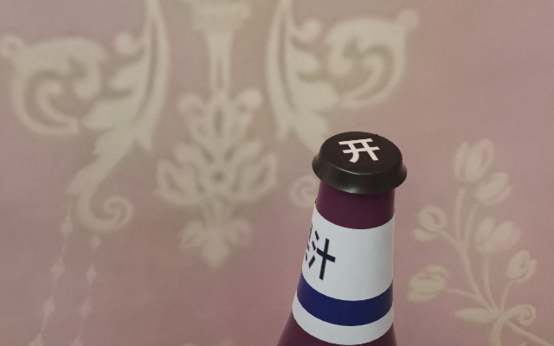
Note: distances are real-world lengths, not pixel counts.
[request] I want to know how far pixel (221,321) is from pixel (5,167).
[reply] Approximately 141 mm.
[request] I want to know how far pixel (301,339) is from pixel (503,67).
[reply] Approximately 190 mm.
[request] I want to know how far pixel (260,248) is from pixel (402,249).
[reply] Approximately 76 mm.
